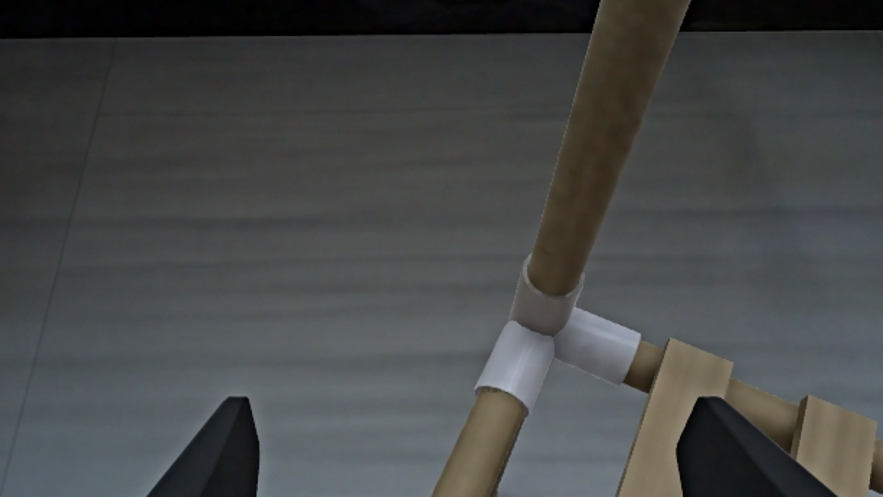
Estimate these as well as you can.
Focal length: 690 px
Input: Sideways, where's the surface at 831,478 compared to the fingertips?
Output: right 12.8 cm
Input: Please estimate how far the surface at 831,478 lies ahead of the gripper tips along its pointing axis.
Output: 6.0 cm
